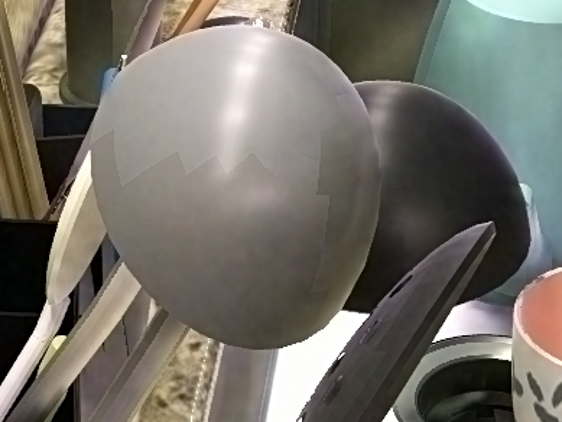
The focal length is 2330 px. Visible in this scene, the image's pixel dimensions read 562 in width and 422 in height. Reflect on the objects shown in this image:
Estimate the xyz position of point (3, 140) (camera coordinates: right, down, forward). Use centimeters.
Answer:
(-9.8, -2.5, 82.4)

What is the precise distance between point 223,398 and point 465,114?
376 mm

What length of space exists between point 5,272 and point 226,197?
0.921ft

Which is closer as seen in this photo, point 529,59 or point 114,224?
point 114,224

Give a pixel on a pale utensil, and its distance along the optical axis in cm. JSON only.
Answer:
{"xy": [90, 231], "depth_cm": 74.4}

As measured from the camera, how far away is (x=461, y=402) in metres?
1.20

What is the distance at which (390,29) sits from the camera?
1359 mm

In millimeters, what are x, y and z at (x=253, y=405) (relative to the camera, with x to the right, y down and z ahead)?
(-13, 92, 1104)

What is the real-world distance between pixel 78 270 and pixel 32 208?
90 millimetres

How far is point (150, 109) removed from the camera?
0.54 meters

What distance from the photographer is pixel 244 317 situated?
1.769 feet

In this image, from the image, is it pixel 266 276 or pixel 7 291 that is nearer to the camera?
pixel 266 276

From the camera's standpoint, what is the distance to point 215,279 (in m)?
0.53

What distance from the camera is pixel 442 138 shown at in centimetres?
60.5

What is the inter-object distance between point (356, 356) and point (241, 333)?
0.10 m

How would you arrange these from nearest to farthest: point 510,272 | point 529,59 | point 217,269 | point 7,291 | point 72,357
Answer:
point 217,269, point 510,272, point 72,357, point 7,291, point 529,59

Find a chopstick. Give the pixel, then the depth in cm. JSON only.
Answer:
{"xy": [18, 191], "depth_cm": 82.6}

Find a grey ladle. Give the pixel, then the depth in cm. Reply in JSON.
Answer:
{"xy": [249, 185], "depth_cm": 53.0}

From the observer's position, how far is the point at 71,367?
681 mm

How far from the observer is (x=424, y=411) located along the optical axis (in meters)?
1.18
